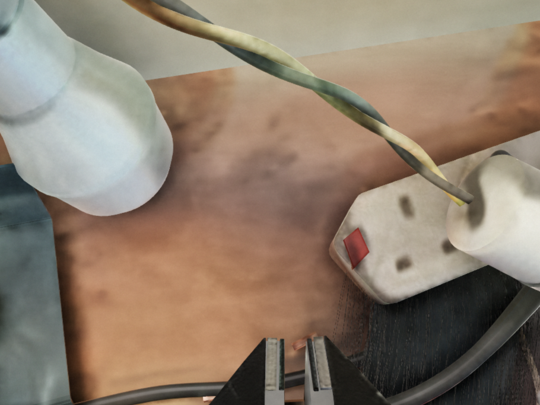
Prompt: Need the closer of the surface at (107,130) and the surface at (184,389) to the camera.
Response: the surface at (107,130)

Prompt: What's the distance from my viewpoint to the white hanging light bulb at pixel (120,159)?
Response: roughly 17.4 centimetres

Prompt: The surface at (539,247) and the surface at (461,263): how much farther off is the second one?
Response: roughly 6.9 centimetres

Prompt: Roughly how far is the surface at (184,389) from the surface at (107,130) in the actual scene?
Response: roughly 11.7 centimetres

